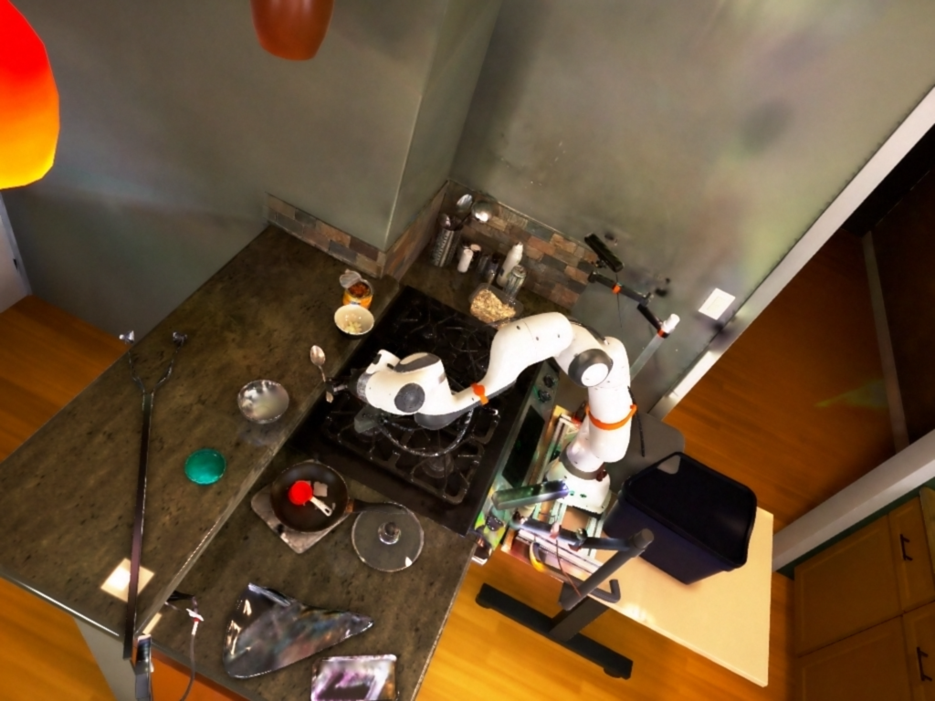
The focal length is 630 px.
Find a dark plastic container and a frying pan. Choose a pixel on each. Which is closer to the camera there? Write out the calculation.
Dark plastic container: pixel (708, 496), depth ≈ 189.7 cm
Frying pan: pixel (278, 490), depth ≈ 164.5 cm
Comparison: 164.5 < 189.7
Closer to the camera: frying pan
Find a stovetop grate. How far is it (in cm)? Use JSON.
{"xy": [387, 464], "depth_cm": 177.7}
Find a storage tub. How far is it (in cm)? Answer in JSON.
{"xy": [684, 561], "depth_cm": 187.1}
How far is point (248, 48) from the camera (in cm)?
167.0
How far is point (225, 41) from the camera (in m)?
1.680
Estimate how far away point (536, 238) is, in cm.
232.8
